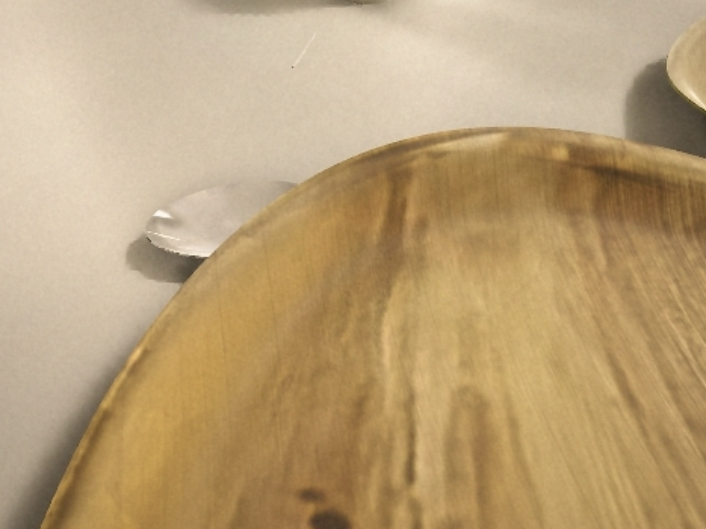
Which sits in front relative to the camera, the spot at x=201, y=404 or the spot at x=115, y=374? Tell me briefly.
The spot at x=201, y=404 is closer to the camera.

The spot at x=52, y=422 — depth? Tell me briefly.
Roughly 132 mm from the viewpoint.

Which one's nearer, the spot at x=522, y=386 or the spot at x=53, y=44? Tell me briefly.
the spot at x=522, y=386

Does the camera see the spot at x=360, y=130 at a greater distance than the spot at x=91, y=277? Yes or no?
Yes

